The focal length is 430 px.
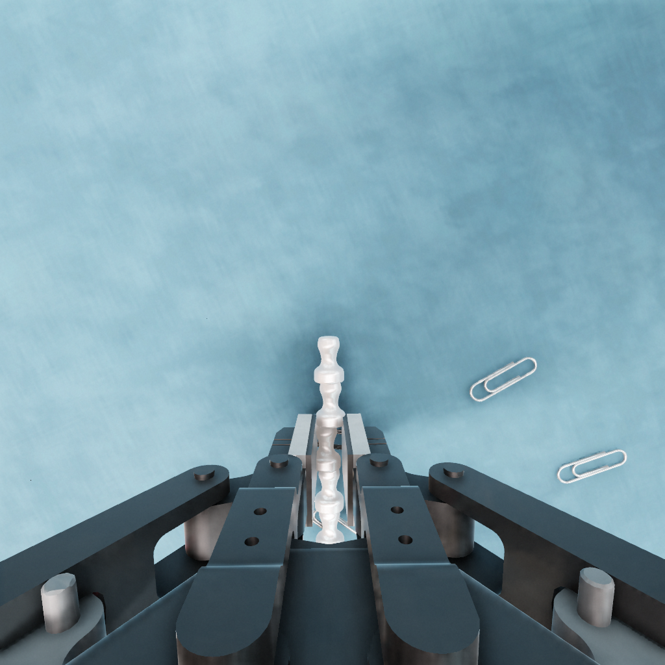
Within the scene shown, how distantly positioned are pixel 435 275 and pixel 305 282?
5.0 cm

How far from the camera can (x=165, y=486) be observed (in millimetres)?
101

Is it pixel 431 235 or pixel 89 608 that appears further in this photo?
pixel 431 235

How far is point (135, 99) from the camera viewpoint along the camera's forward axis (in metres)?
0.155

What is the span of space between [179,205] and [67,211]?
0.042m

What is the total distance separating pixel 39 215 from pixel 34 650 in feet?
0.481

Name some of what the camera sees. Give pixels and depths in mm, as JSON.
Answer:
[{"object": "silver paperclip", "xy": [492, 376], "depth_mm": 165}, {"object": "white knobbly rod", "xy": [330, 476], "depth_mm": 151}]

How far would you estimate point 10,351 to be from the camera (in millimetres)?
166

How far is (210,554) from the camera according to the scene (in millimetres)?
103

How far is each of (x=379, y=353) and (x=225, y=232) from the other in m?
0.075

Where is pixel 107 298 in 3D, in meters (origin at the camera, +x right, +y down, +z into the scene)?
(-0.087, -0.013, 0.163)

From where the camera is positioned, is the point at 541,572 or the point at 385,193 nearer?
the point at 541,572

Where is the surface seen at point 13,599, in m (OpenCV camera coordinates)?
(-0.050, 0.042, 0.067)

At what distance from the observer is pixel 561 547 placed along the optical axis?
0.078 metres

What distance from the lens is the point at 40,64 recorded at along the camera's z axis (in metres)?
0.154

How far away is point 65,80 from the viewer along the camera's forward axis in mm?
154

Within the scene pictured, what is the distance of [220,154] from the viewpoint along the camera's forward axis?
15.7cm
